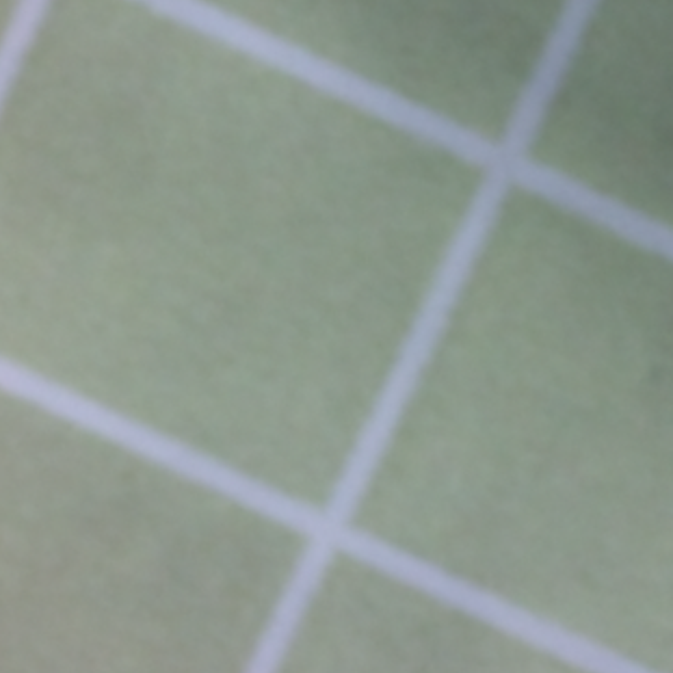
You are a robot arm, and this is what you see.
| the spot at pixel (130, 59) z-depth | 0.13 m. |
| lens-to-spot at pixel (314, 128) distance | 0.13 m. |
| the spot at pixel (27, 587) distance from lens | 0.14 m. |
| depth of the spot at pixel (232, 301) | 0.13 m. |
